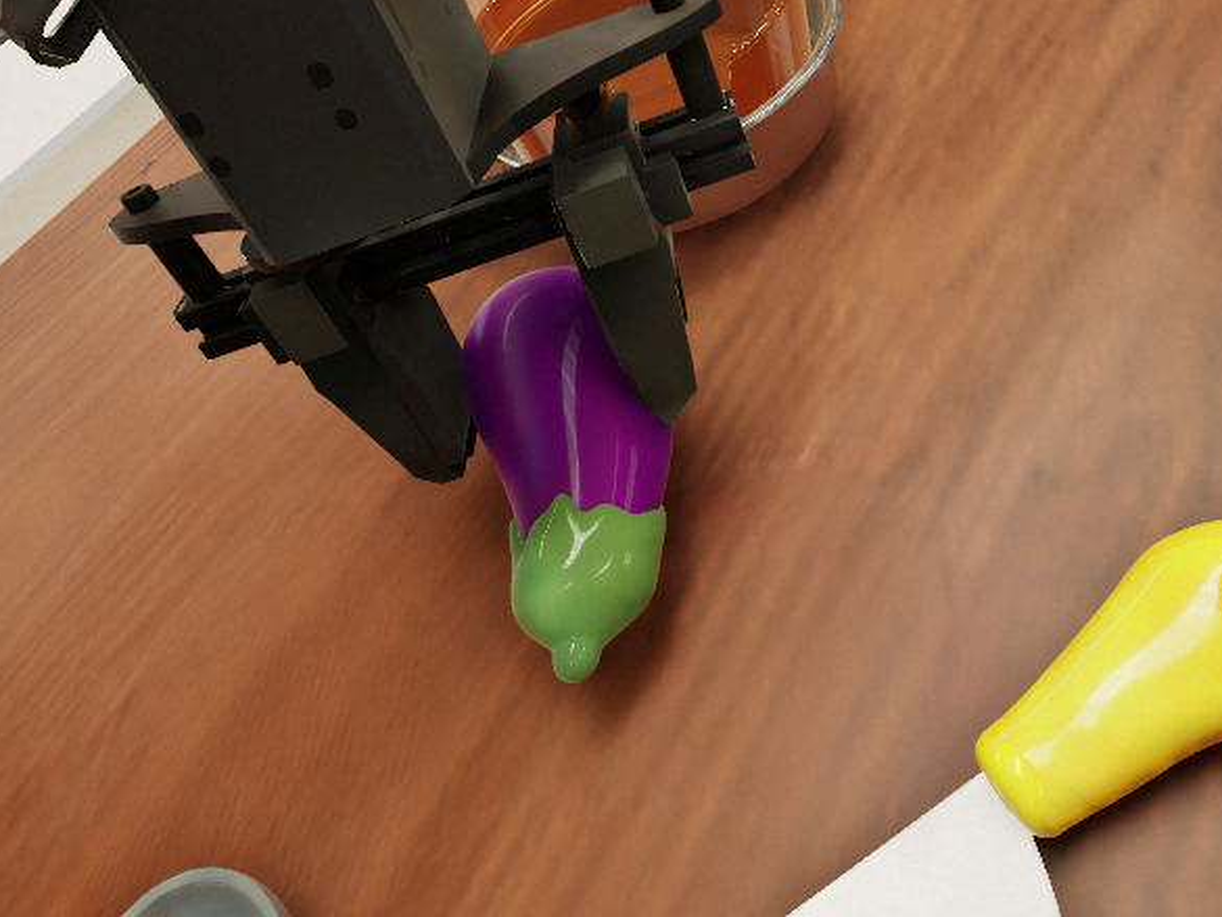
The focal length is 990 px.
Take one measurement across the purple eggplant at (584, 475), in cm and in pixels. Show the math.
True span ~ 6.8 cm
Edge pixels: (540, 269), (618, 633)
Apparent span = sqrt((618 - 540)**2 + (633 - 269)**2) = 372 px
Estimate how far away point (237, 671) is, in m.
0.196
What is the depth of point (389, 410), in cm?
16.7
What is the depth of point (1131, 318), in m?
0.189
